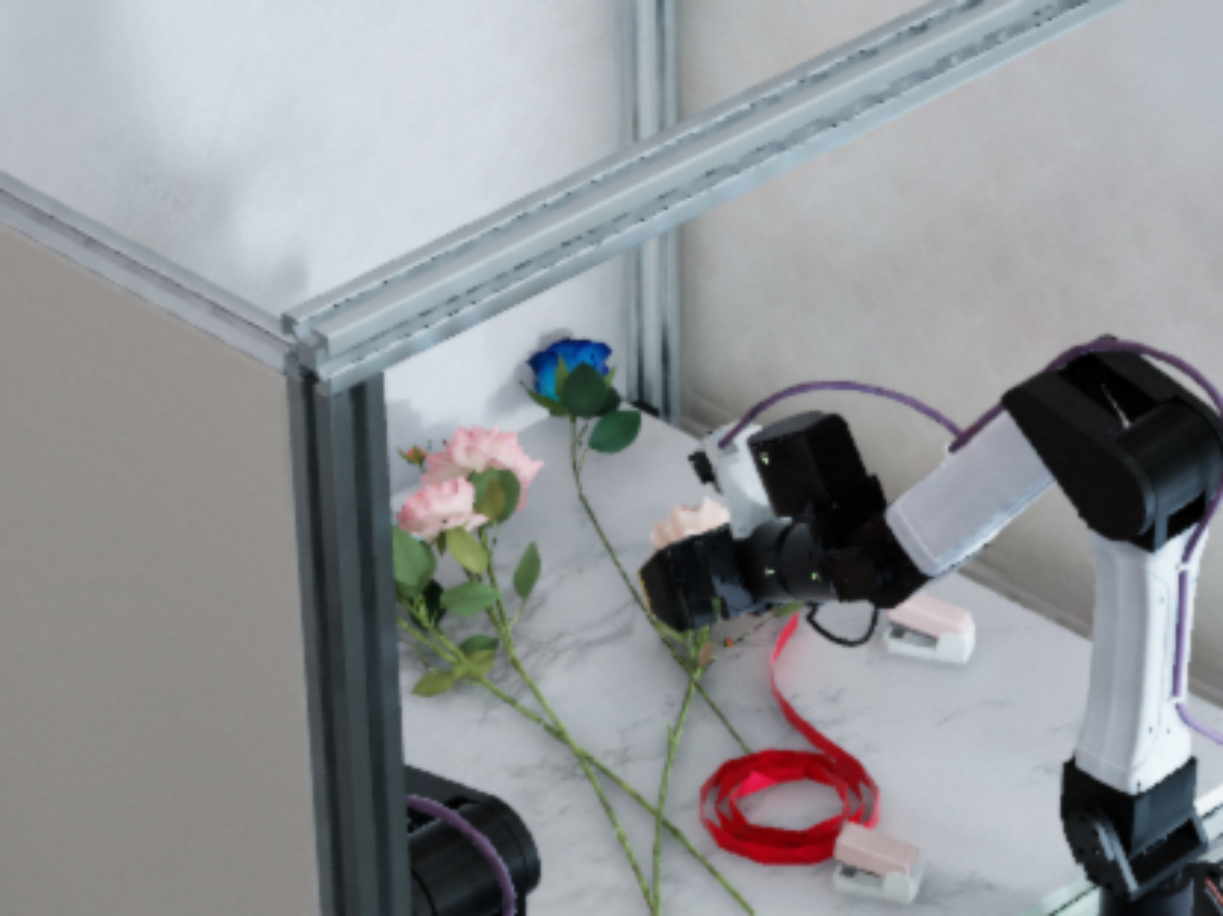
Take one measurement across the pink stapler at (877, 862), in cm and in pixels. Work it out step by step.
True size ~ 6.1 cm
Endpoints: (833, 854), (921, 871)
Apparent size = sqrt((921 - 833)**2 + (871 - 854)**2) = 90 px
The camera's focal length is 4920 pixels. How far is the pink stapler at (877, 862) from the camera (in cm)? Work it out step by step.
Distance = focal length * true size / apparent size = 4920 * 6.1 / 90 = 333.5 cm
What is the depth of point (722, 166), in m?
2.212
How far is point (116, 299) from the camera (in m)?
2.153
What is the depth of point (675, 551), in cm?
342.7
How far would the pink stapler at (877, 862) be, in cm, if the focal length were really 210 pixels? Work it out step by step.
Distance = focal length * true size / apparent size = 210 * 6.1 / 90 = 14.2 cm
